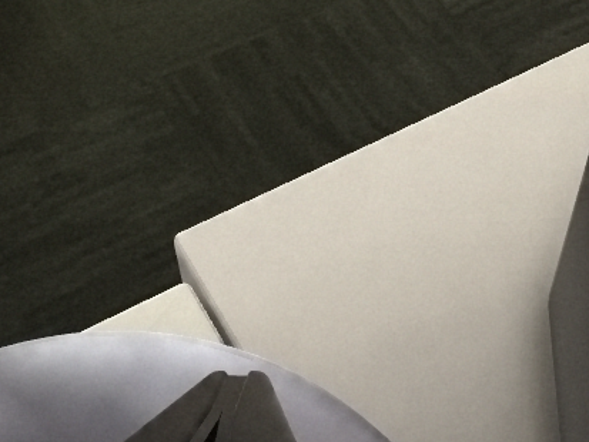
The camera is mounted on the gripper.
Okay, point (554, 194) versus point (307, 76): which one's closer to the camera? Point (554, 194).
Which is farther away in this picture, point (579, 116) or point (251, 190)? Point (251, 190).
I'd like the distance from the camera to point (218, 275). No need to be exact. ~12 in.
